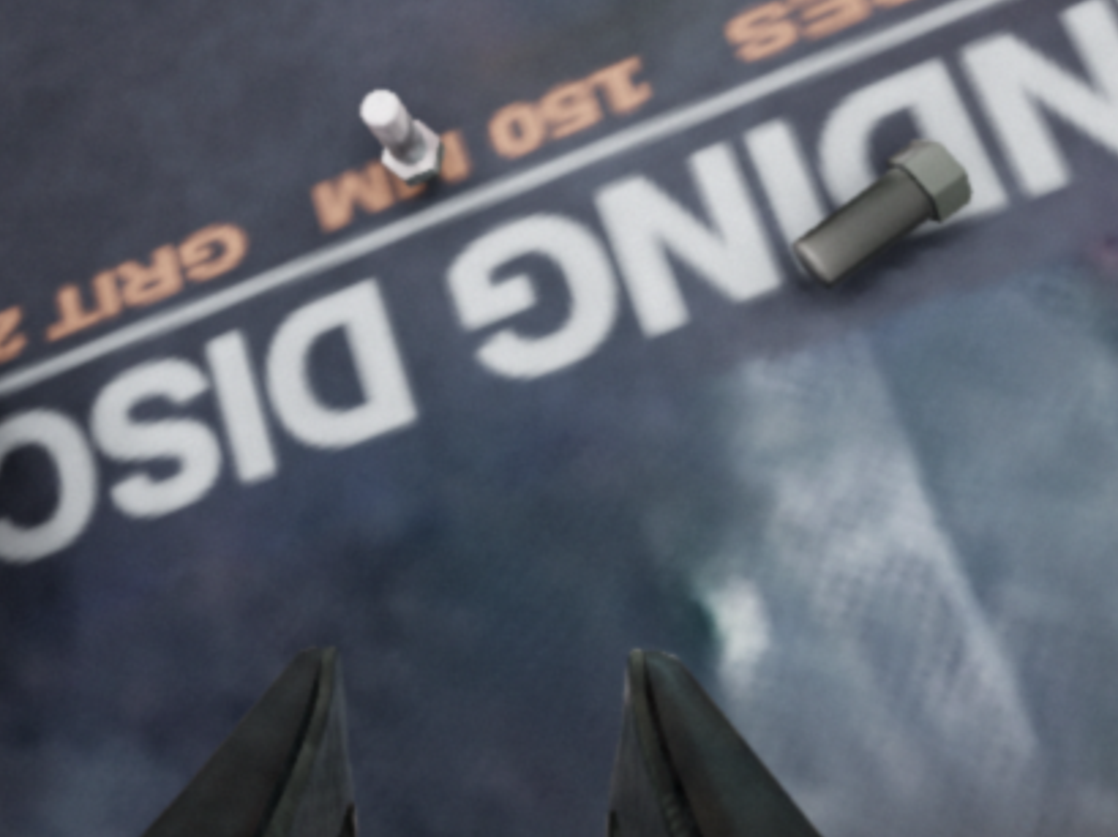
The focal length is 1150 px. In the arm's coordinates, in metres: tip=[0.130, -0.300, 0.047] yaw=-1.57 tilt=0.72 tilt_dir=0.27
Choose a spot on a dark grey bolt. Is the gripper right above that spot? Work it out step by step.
Dark grey bolt: at (925, 181)
Going straight down, the gripper lands at: (592, 662)
Gap right in the image ≈ 0.048 m
Gap up in the image ≈ 0.065 m
Image right, in the arm's axes = (cos(yaw), sin(yaw)) = (cos(-1.57), sin(-1.57)) = (0.001, -1.000)
Image up, in the arm's axes = (-sin(yaw), cos(yaw)) = (1.000, 0.001)
Move = gap right × image right + gap up × image up = 0.048 × (0.001, -1.000) + 0.065 × (1.000, 0.001) = (0.065, -0.048) m
Goal = tip + move = (0.130, -0.300) + (0.065, -0.048) = (0.195, -0.348) m
Distance to move = √(0.065² + (-0.048)²) = 0.081 m
Lined up (within 0.02 m)? 0.081 ≥ 0.02, so no
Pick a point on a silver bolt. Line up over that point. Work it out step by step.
Silver bolt: at (418, 151)
Going straight down, the gripper lands at: (592, 662)
Gap right in the image ≈ -0.025 m
Gap up in the image ≈ 0.076 m
Image right, in the arm's axes = (cos(yaw), sin(yaw)) = (cos(-1.57), sin(-1.57)) = (0.001, -1.000)
Image up, in the arm's axes = (-sin(yaw), cos(yaw)) = (1.000, 0.001)
Move = gap right × image right + gap up × image up = -0.025 × (0.001, -1.000) + 0.076 × (1.000, 0.001) = (0.076, 0.025) m
Goal = tip + move = (0.130, -0.300) + (0.076, 0.025) = (0.206, -0.275) m
Distance to move = √(0.076² + 0.025²) = 0.080 m
Lined up before the move (within 0.02 m)? 0.080 ≥ 0.02, so no
